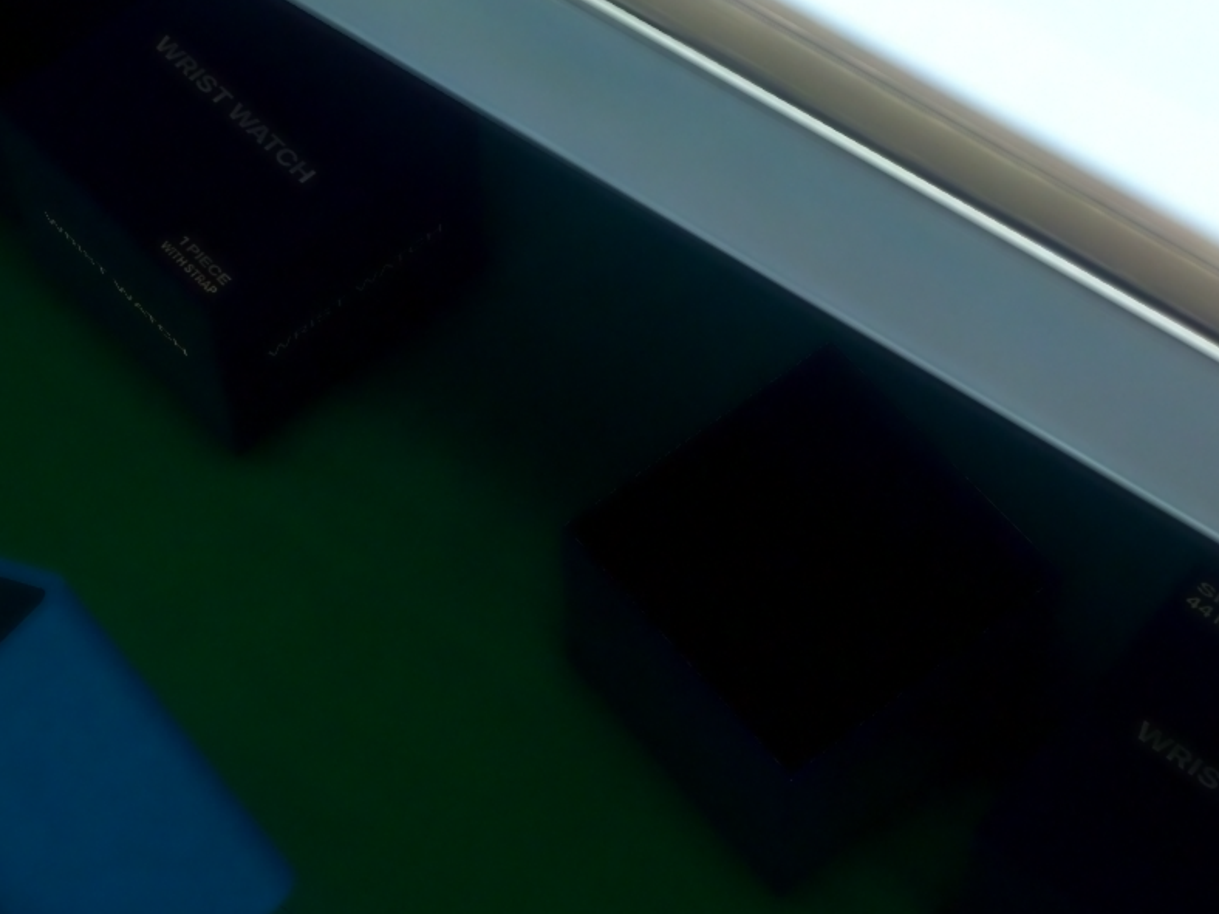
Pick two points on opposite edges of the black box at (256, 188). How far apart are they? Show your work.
Actual size ≈ 11.5 cm
Edge pixels: (123, 12), (380, 350)
Size in pixels = sqrt((380 - 123)^2 + (350 - 12)^2) = 425 px
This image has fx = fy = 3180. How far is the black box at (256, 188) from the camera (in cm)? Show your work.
Depth = focal length * actual size / size in pixels = 3180 * 11.5 / 425 = 86.0 cm
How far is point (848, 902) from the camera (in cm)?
80.2
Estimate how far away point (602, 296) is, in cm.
89.8
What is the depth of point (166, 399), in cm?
88.0
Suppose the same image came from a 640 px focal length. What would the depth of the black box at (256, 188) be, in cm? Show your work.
Depth = focal length * actual size / size in pixels = 640 * 11.5 / 425 = 17.3 cm
